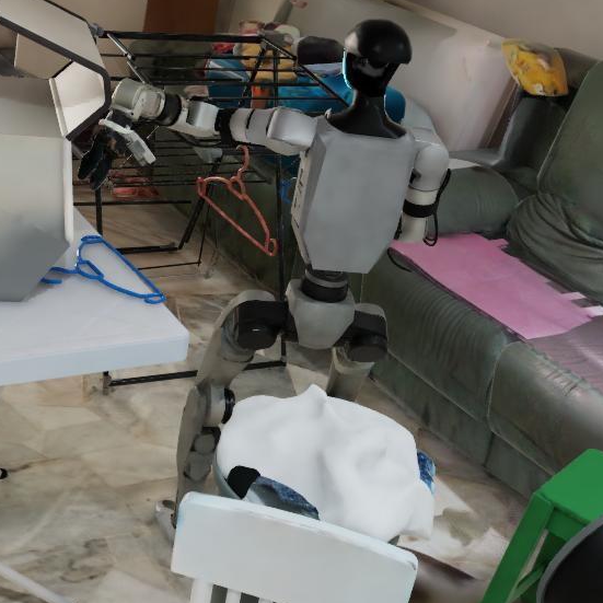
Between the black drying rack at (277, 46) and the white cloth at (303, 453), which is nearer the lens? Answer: white cloth
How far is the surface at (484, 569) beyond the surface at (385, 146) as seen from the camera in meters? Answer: 0.64
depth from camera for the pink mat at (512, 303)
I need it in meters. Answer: 2.96
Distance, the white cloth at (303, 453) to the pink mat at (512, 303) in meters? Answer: 1.36
